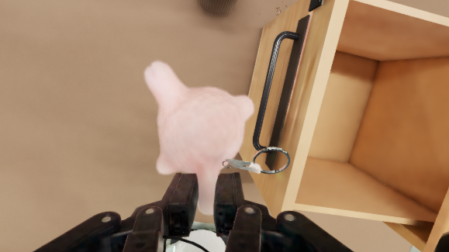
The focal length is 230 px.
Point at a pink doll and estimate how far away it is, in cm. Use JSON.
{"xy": [200, 141], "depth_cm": 16.5}
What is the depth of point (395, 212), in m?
0.360
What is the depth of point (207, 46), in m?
0.534
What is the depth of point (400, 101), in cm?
49.6
